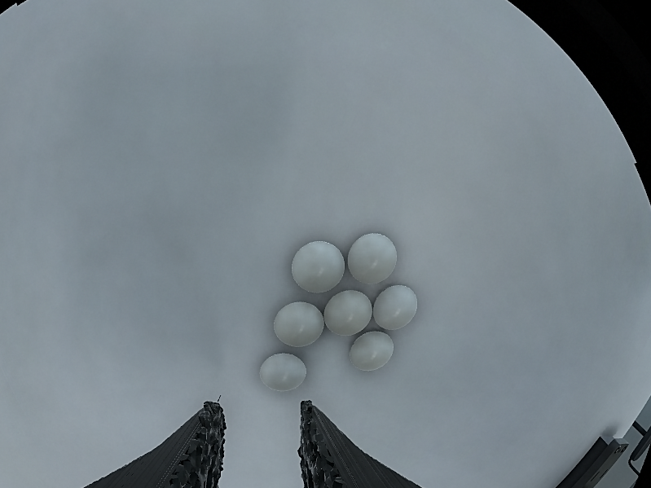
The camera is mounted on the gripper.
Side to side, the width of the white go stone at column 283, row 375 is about 0.7 inches.
